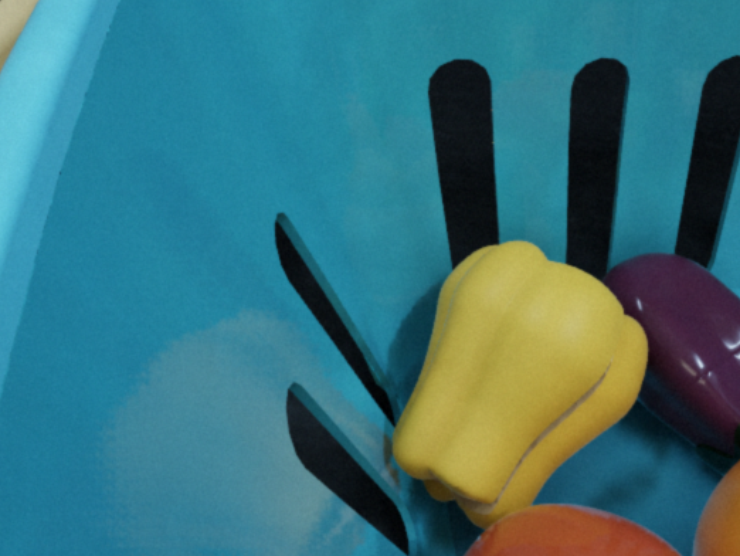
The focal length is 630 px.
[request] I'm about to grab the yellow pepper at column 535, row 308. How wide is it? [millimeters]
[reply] 36 millimetres
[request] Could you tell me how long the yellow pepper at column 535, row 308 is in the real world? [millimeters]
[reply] 52 millimetres
